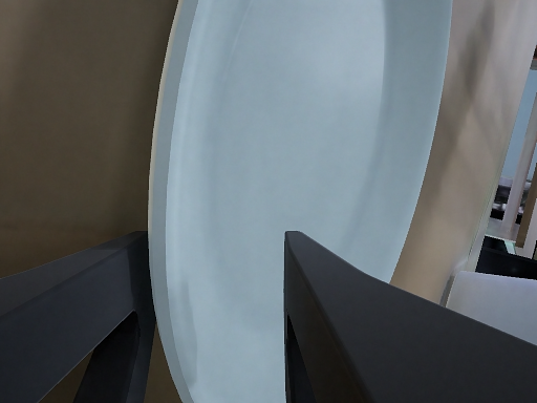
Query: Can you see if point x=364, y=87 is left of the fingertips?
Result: No.
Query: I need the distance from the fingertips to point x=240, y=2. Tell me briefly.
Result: approx 0.046 m
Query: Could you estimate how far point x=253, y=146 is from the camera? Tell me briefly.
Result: That's 0.118 m.
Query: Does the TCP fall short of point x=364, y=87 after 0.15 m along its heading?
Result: No.
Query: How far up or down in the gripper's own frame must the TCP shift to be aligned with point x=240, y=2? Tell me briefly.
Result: Shift 0.040 m up.
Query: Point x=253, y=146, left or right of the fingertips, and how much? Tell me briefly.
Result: Approximately 0.005 m right.
